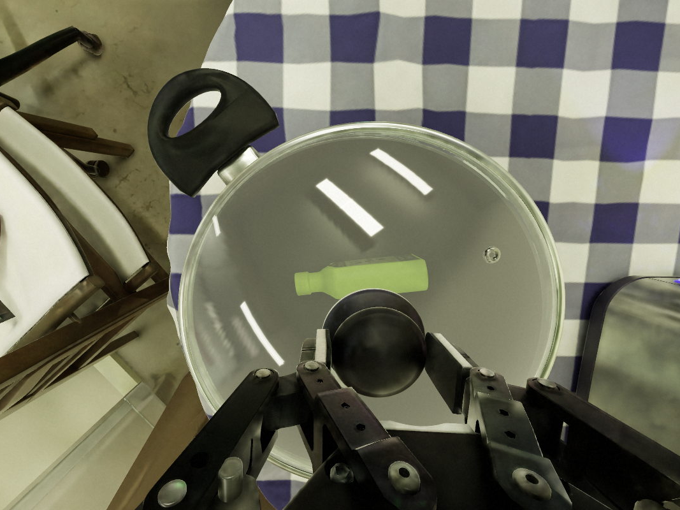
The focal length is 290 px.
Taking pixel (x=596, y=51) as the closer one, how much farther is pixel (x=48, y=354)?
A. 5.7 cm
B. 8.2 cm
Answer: B
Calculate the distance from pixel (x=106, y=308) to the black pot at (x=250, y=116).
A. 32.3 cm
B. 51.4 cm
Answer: B
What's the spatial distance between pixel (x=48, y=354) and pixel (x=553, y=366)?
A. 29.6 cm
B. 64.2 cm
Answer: B
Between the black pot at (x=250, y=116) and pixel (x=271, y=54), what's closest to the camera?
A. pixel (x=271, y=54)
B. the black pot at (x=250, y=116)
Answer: B
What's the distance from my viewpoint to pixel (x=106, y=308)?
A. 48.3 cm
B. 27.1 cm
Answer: A
